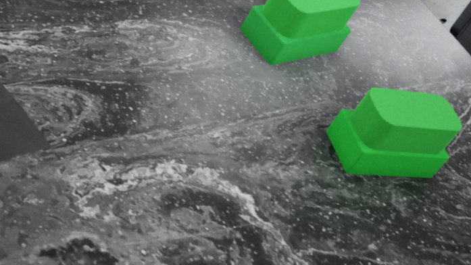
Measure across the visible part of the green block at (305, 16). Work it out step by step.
Actual span ~ 7.2 cm
Endpoints: (241, 30), (358, 5)
Apparent span = sqrt((358 - 241)**2 + (30 - 5)**2) = 120 px
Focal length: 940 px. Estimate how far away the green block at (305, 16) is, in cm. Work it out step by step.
Depth = focal length * actual span / apparent span = 940 * 7.2 / 120 = 56.4 cm
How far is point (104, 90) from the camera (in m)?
0.47
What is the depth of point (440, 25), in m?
0.68
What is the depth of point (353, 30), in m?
0.62
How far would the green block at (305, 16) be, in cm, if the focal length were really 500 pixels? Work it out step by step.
Depth = focal length * actual span / apparent span = 500 * 7.2 / 120 = 30.0 cm
